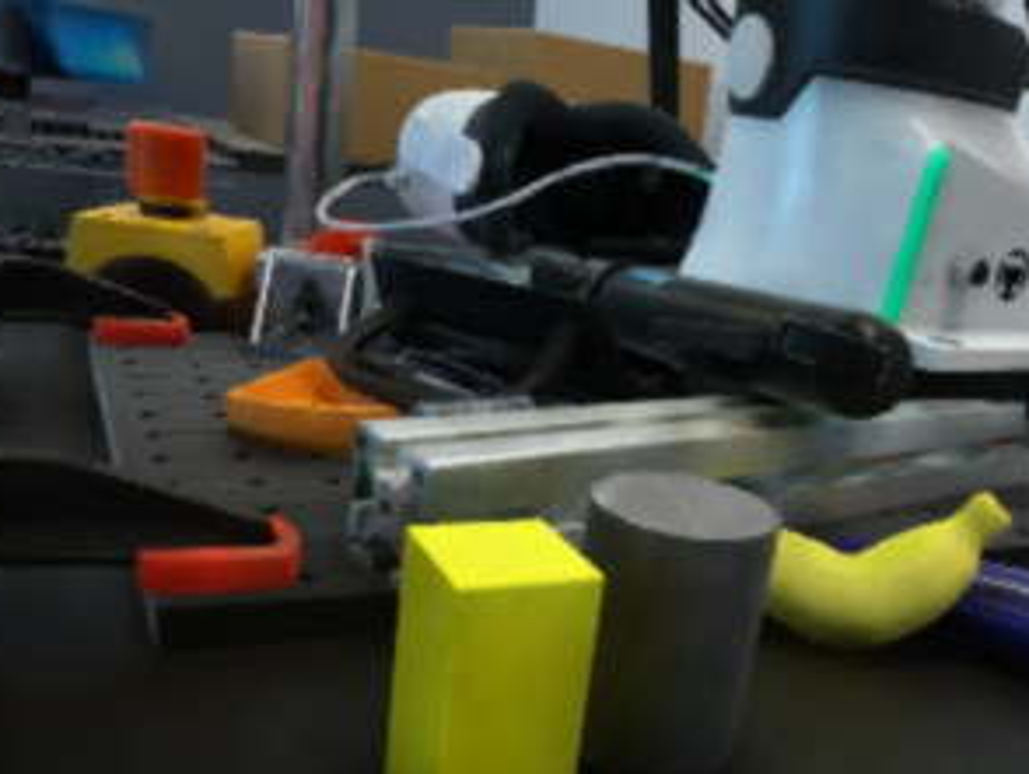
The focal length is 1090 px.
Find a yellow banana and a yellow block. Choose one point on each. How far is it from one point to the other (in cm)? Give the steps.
Yellow banana: at (824, 576), depth: about 32.6 cm
Yellow block: at (456, 667), depth: about 19.7 cm
Gap in the image plane: about 8.4 cm
Depth gap = 32.6 - 19.7 = 12.9 cm
Distance = sqrt(gap in the image plane^2 + depth gap^2) = sqrt(8.4^2 + 12.9^2) = 15.4 cm
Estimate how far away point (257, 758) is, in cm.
23.8
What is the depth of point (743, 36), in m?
0.460
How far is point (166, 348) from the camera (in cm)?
49.8
